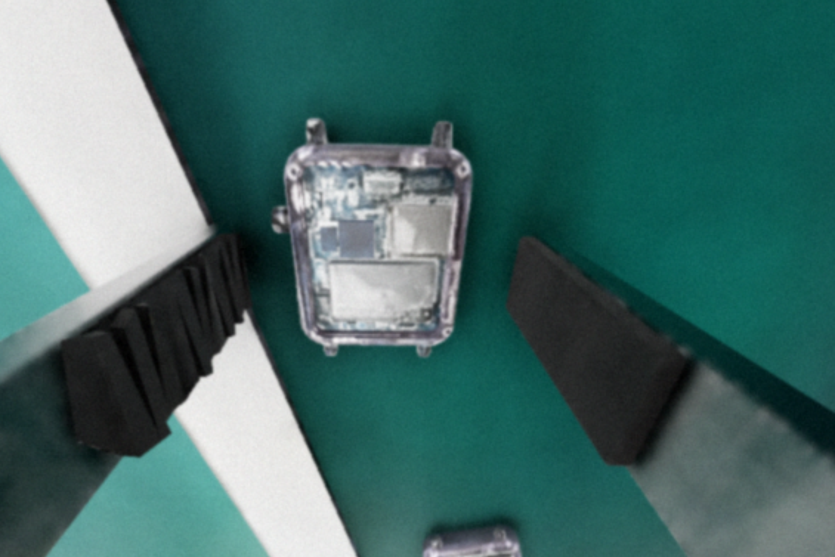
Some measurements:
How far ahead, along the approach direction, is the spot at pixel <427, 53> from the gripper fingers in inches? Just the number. 0.2
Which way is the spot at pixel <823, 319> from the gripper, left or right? right
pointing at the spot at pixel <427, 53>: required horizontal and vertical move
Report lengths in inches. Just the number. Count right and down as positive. 0.4, -1.7
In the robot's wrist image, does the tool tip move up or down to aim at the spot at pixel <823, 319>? down
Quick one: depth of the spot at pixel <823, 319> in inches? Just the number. 3.9
